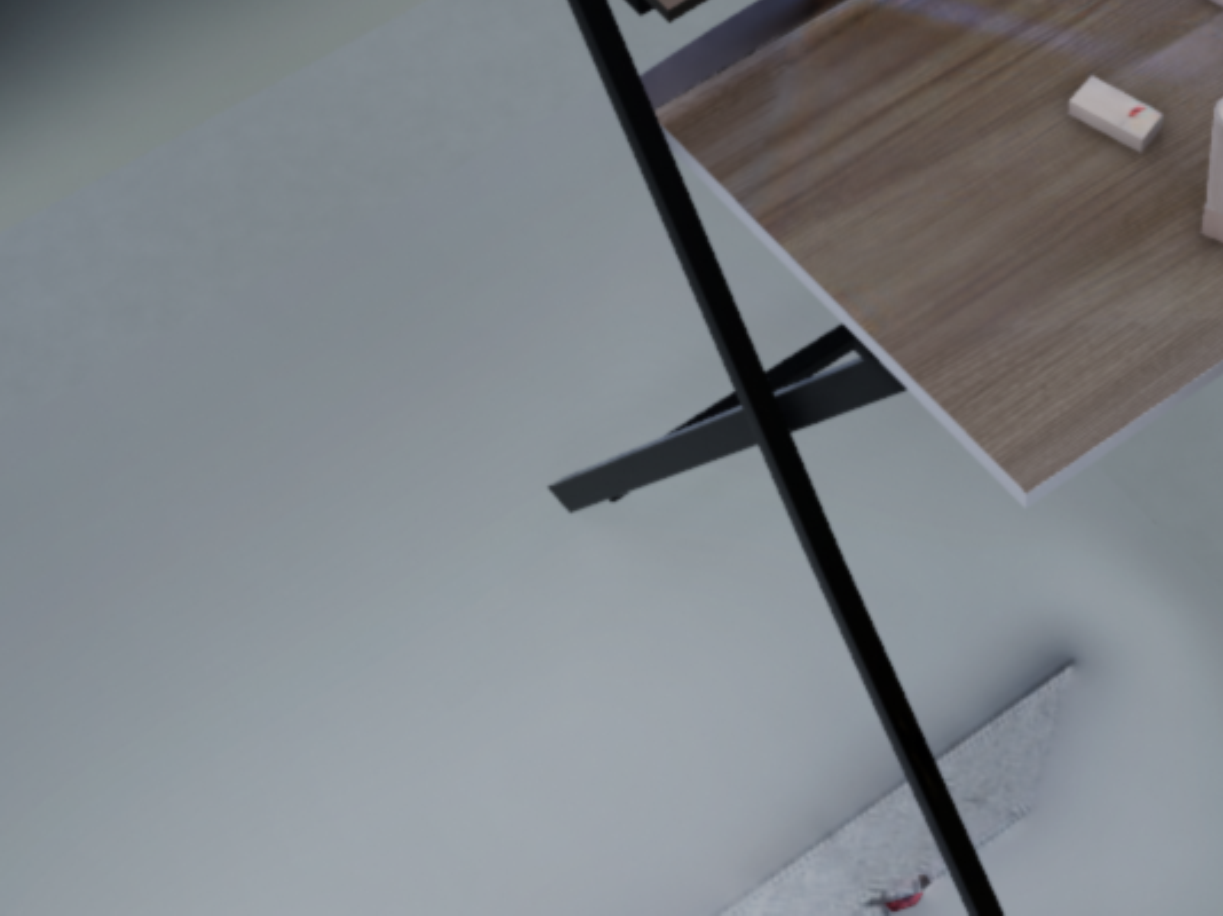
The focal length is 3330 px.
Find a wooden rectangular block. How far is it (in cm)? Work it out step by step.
Location: (1109, 115)
Edge pixels: (1076, 92), (1154, 134)
Size in pixels = √((1154 - 1076)² + (134 - 92)²) = 89 px
Real size ≈ 6.3 cm
Distance = focal length × real size / size in pixels = 3330 × 6.3 / 89 = 235.7 cm
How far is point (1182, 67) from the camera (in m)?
2.355
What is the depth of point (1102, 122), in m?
2.306
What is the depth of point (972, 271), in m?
2.235
